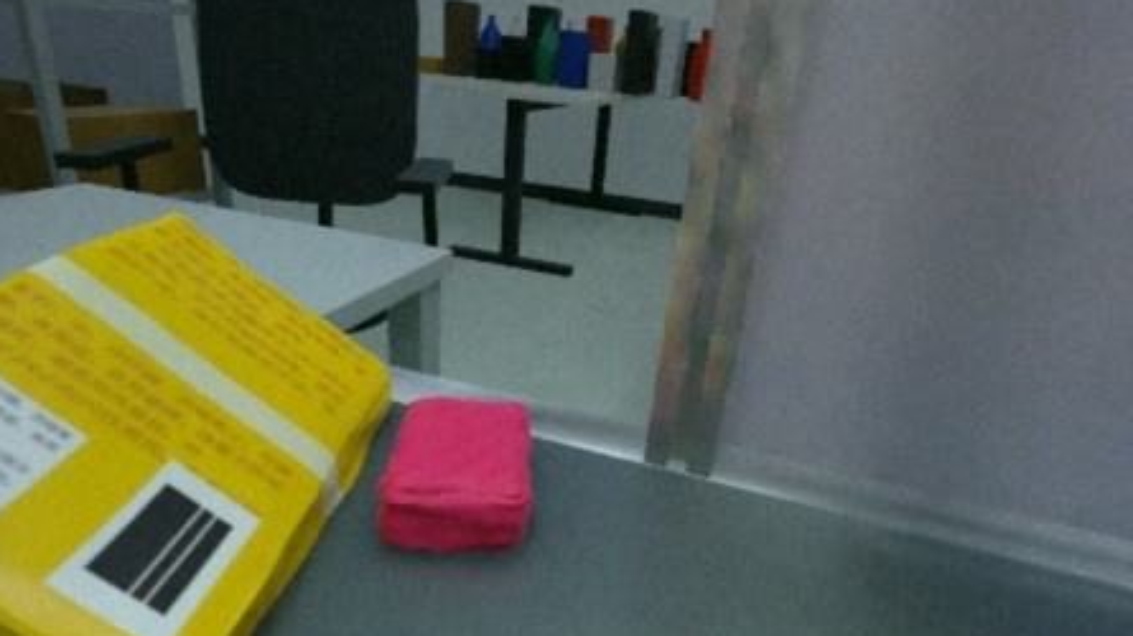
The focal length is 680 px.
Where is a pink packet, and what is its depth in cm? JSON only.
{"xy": [479, 494], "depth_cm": 23.1}
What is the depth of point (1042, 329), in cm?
26.6
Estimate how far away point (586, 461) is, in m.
0.30
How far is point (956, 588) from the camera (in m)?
0.24
